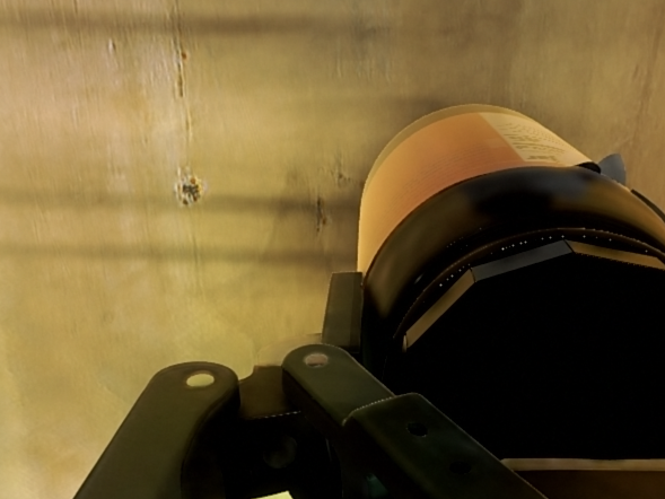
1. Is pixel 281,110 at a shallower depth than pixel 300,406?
no
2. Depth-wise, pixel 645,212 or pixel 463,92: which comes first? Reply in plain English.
Pixel 645,212 is the nearer one.
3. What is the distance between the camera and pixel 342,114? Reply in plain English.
252 millimetres.
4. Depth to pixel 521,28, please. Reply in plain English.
Approximately 241 millimetres.
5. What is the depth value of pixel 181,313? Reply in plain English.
About 281 millimetres.
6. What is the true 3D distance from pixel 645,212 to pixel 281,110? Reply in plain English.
Best guess: 147 millimetres.
